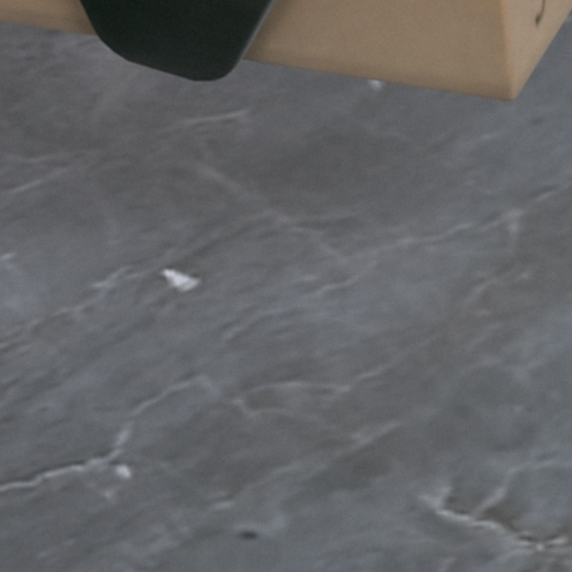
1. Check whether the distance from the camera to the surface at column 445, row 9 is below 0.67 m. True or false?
True
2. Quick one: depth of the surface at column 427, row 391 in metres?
Maybe 0.54 m.
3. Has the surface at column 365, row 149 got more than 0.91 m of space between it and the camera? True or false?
False
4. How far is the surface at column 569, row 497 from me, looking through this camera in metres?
0.53 m from the camera.
